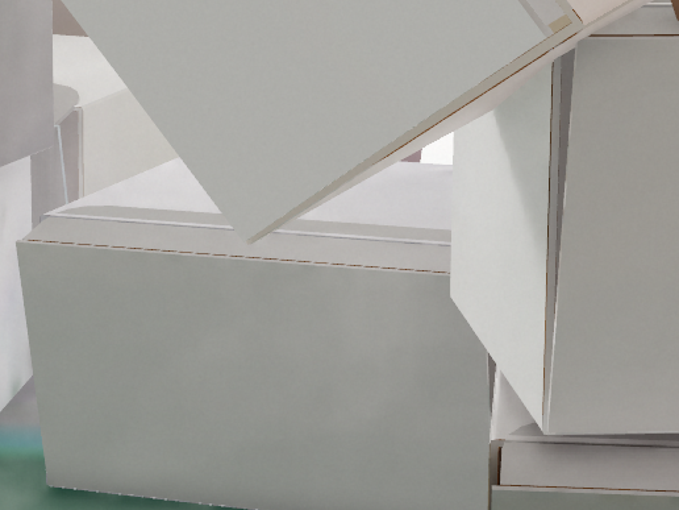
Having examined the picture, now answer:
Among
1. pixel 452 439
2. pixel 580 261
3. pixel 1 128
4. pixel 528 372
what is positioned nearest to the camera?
pixel 580 261

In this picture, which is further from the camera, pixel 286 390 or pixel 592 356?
pixel 286 390

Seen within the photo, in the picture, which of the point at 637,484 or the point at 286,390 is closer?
the point at 637,484

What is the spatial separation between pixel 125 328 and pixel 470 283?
0.122m

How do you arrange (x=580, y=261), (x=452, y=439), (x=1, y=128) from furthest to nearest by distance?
(x=1, y=128) → (x=452, y=439) → (x=580, y=261)

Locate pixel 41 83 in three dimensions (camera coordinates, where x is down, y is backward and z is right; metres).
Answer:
(-0.045, -0.610, -0.078)

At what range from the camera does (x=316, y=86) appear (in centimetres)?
32.8

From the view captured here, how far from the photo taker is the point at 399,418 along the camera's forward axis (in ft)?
1.666

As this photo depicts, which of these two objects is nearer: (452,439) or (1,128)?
(452,439)

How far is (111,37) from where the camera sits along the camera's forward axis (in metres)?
0.355

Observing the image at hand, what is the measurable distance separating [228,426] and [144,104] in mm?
177

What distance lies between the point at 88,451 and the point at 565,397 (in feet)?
0.689

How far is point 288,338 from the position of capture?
508 millimetres

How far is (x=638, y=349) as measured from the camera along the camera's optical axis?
1.144 feet

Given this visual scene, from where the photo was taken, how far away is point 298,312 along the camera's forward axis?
0.505 m

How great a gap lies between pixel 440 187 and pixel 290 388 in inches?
3.17

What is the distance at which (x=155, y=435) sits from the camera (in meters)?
0.530

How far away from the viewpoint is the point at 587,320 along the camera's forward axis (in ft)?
1.135

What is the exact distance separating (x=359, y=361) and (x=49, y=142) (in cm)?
14.9

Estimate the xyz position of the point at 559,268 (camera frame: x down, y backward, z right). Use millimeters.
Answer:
(2, -342, 32)

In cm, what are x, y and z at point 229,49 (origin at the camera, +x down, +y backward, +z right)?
(-3.0, -33.7, -1.6)

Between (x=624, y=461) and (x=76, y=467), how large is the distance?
214mm

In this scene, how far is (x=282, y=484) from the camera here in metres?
0.525
